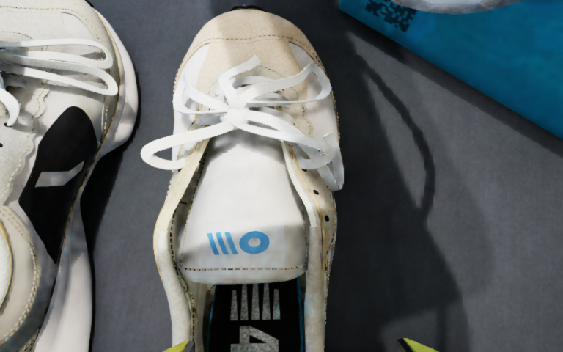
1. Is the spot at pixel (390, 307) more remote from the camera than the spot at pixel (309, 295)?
Yes.
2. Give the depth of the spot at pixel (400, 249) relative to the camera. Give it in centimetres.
Approx. 25.9cm.
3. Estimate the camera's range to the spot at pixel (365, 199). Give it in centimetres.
Approx. 26.8cm.
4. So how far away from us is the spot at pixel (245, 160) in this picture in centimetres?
Approx. 18.9cm.
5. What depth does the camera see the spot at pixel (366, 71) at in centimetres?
Approx. 29.5cm.
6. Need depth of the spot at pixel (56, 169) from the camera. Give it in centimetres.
Approx. 20.5cm.
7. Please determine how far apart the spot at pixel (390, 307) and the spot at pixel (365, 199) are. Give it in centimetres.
Approx. 7.9cm.
